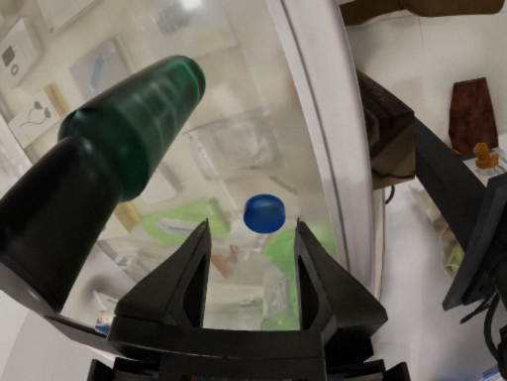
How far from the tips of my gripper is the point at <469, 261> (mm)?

Approx. 229mm

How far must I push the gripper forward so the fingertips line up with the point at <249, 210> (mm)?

Approx. 11mm

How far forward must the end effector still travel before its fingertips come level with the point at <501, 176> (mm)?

Approx. 17mm

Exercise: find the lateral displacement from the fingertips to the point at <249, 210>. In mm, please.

Left: 2mm

